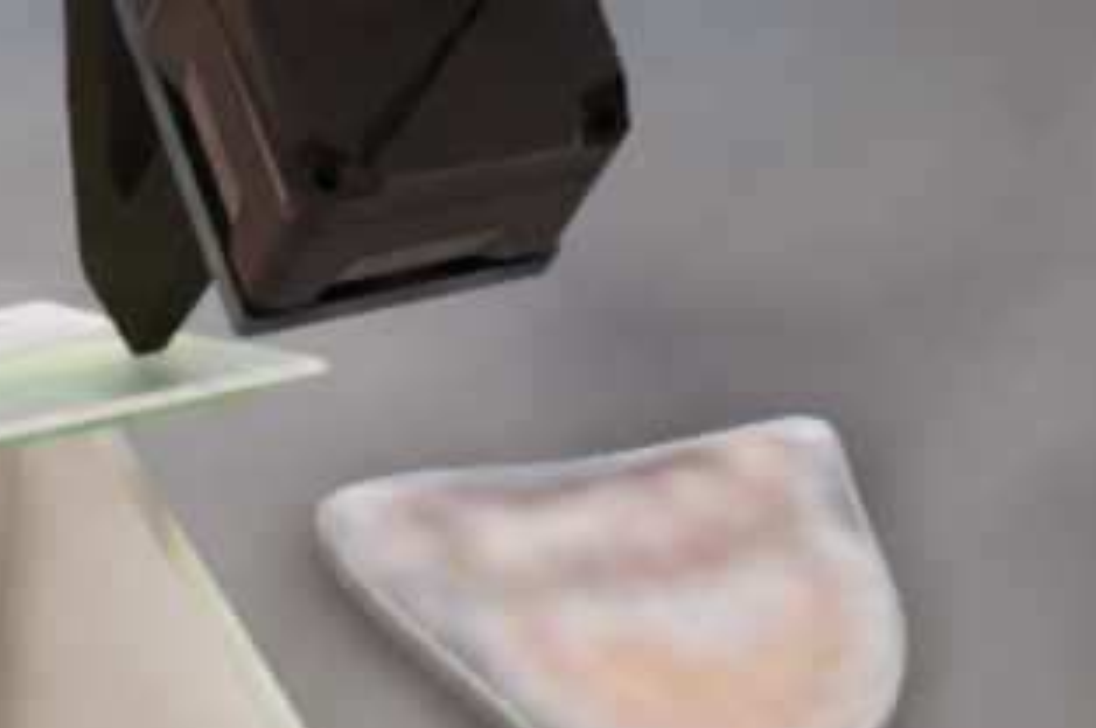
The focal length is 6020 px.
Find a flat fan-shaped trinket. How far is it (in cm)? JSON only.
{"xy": [702, 607], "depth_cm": 68.8}
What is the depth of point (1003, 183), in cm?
75.7
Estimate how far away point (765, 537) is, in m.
0.698
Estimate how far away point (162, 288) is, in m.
0.547
